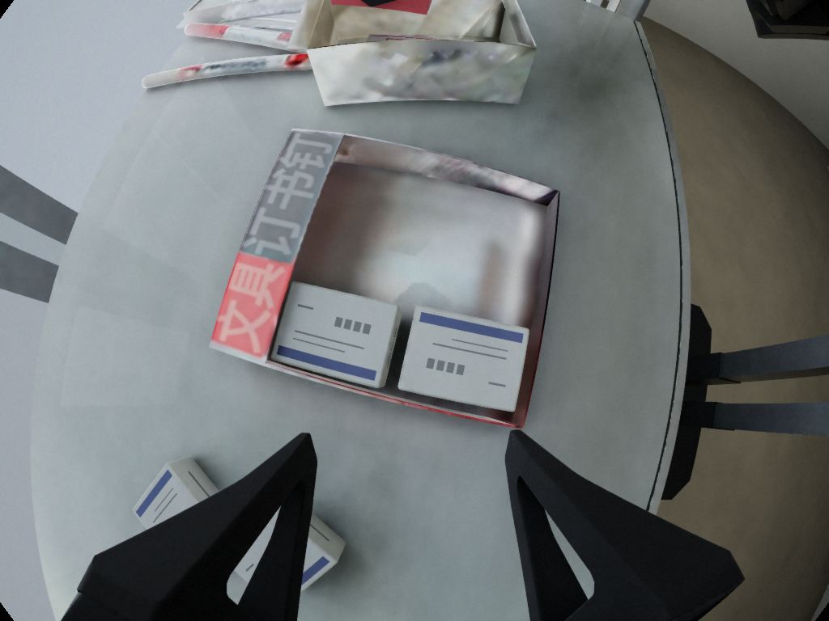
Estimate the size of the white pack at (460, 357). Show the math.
True span ≈ 5.4 cm
Edges: (406, 346), (522, 371)
Span in the image = √((522 − 406)² + (371 − 346)²) = 119 px
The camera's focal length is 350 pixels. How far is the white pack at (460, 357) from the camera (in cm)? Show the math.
Depth = focal length × true span / span in the image = 350 × 5.4 / 119 = 15.9 cm
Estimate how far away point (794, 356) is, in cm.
29.6
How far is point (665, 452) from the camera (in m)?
0.166
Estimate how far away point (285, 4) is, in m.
0.230
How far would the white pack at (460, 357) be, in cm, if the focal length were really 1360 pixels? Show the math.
Depth = focal length × true span / span in the image = 1360 × 5.4 / 119 = 61.7 cm
